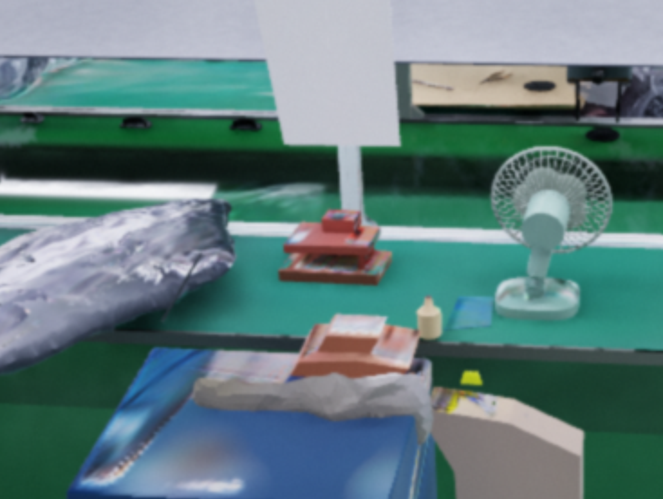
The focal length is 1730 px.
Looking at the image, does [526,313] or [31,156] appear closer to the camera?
[526,313]

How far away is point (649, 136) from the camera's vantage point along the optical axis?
415.3cm

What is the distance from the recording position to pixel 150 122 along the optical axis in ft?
14.499

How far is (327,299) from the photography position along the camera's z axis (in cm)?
347.9

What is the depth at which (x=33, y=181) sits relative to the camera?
4128mm

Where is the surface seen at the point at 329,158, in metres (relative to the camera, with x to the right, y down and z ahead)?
(-0.004, -0.219, 4.150)

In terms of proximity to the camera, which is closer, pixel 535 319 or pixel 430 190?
pixel 535 319

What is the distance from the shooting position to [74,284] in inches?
132.03

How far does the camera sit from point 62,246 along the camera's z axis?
11.499 feet

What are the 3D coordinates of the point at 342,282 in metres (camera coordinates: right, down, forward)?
(0.022, 0.068, 3.528)

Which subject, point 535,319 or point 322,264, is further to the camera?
point 322,264

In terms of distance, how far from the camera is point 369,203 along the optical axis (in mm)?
3897

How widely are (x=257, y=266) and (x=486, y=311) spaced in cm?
53.0

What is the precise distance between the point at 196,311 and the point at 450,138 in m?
1.018

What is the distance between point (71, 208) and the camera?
13.027 feet

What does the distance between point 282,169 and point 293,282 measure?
0.611 metres

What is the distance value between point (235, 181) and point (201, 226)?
1.634 ft
